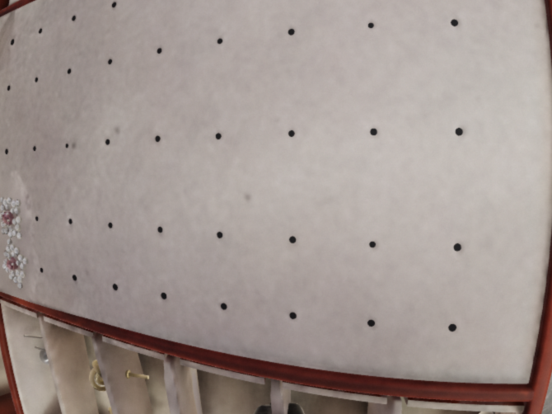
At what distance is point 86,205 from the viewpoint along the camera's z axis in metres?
0.09

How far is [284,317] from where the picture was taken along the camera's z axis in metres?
0.07

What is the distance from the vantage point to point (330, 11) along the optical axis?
2.61 inches

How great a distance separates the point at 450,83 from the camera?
6.1 centimetres

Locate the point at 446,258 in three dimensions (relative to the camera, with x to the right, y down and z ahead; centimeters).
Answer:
(2.8, 0.9, 6.4)

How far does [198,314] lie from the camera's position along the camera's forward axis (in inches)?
3.24

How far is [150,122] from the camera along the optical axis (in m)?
0.08

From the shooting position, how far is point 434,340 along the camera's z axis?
0.215 ft

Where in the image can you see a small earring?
[7, 216]

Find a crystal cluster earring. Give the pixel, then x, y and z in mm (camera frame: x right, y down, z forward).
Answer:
(10, 248), at (-78, 13, 103)

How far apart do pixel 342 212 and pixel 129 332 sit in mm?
57

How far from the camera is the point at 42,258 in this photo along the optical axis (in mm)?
99

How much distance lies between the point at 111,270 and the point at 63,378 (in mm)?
51

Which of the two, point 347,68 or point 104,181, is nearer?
point 347,68

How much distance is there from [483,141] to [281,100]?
0.116 feet

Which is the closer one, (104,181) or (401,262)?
(401,262)

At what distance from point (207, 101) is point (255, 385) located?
72mm

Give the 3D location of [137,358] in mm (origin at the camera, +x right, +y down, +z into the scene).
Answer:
(-42, 45, 113)
